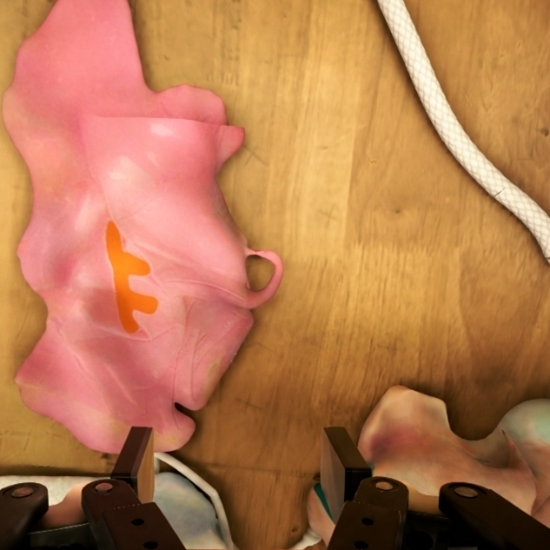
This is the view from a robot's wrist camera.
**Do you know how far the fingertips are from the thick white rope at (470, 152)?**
Roughly 26.6 cm.

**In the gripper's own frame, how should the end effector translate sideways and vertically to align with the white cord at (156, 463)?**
Left: 4.9 cm and down: 9.1 cm.

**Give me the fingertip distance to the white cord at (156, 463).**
Roughly 23.4 cm.

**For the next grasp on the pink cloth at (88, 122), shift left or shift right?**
Left.

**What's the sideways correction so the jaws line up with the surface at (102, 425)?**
Left: 8.1 cm.

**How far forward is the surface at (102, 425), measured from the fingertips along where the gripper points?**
Roughly 18.0 cm.

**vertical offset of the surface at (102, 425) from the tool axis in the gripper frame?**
Down: 5.3 cm.

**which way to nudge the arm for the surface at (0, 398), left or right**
Left.

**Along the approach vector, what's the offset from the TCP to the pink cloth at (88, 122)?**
Roughly 16.2 cm.

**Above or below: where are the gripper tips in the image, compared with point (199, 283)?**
Below.

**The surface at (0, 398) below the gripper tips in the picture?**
No.

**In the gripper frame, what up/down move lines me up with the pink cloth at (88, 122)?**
Up: 13.8 cm.

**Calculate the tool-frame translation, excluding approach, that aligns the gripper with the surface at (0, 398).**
Left: 16.2 cm and down: 4.7 cm.

